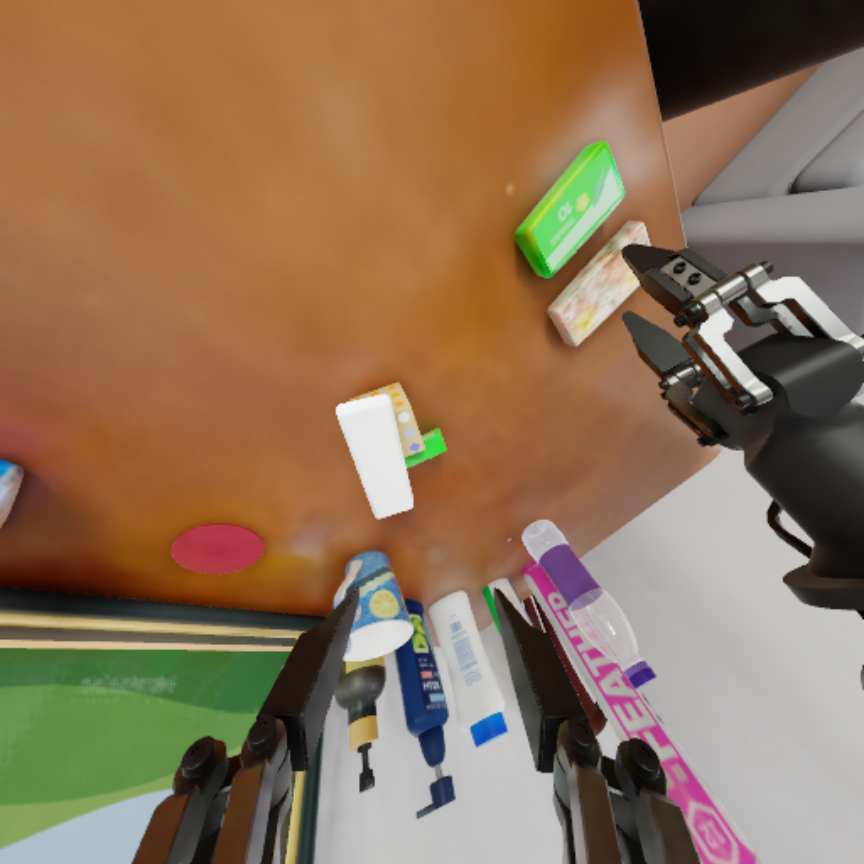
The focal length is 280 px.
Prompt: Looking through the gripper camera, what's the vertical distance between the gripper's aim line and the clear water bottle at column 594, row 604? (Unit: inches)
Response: down: 7.7

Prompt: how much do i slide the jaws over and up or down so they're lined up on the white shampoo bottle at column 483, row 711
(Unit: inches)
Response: right: 3.2, down: 15.2

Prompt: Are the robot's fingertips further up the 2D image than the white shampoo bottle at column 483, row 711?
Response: yes

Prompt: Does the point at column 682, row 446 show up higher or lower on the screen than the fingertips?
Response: higher

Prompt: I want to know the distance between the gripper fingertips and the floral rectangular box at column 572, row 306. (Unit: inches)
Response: 10.9

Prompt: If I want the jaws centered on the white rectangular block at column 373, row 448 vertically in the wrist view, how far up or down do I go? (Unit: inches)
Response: up: 2.0

